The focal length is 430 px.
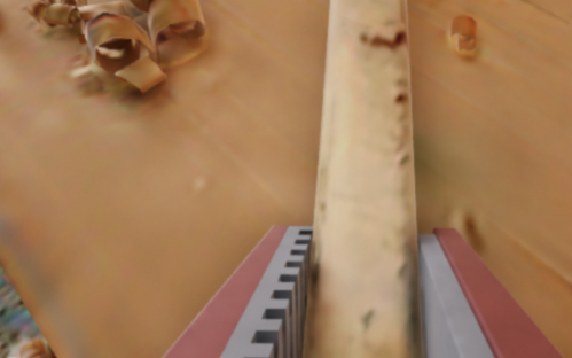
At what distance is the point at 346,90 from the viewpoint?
0.255 feet

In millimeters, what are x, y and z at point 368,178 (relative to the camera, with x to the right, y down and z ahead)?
(14, 0, 67)

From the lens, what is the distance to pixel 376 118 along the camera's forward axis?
73 millimetres

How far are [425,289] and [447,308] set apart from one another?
12 mm

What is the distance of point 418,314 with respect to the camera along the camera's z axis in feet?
0.187

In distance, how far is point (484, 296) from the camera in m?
0.044

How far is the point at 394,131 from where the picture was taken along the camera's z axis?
0.234 ft

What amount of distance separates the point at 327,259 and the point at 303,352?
0.012m

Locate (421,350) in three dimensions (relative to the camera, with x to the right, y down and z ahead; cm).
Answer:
(1.8, 2.3, 5.5)

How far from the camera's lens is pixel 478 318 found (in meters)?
0.040

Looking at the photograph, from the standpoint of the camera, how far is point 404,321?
0.055 meters

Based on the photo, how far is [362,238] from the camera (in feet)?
0.203

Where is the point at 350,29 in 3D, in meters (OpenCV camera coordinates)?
(0.014, -0.030, 0.087)

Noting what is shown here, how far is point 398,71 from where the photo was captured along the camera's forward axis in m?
0.079

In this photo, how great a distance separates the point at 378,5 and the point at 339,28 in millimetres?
11

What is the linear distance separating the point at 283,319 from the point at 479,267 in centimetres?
2.6
